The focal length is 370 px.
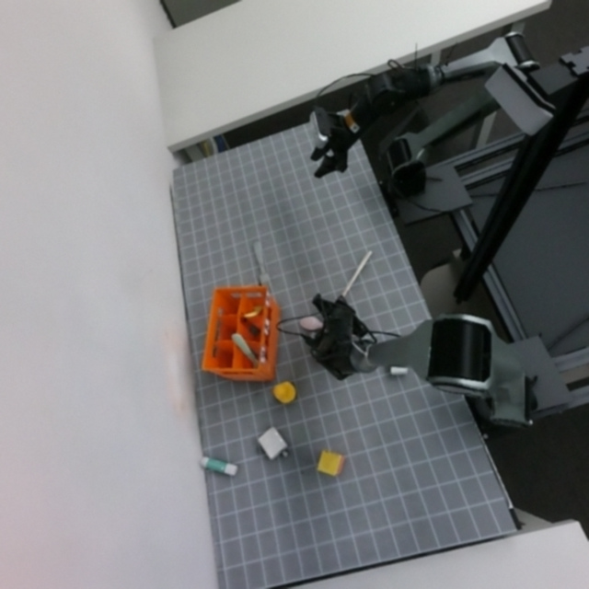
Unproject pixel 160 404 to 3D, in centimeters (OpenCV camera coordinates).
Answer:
(-27.9, 22.9, 76.8)

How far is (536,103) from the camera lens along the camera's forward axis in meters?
0.368

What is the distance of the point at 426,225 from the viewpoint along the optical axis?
183.2cm

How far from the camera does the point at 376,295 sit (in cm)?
92.0

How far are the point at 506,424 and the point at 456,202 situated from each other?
57.0cm

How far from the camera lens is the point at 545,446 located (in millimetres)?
1374

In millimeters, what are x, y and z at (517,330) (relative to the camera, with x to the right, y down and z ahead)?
(534, 87, 882)

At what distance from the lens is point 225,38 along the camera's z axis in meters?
1.530

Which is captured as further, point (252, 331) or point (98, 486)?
point (252, 331)

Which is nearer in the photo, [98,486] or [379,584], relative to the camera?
[98,486]

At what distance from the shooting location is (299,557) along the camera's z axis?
74.3 cm

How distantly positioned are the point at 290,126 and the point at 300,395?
1.924 meters

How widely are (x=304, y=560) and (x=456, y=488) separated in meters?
0.338

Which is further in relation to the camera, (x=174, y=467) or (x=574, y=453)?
(x=574, y=453)

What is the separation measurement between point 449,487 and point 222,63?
161.6cm

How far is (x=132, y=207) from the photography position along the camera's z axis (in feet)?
3.064

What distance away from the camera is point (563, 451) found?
4.448 ft
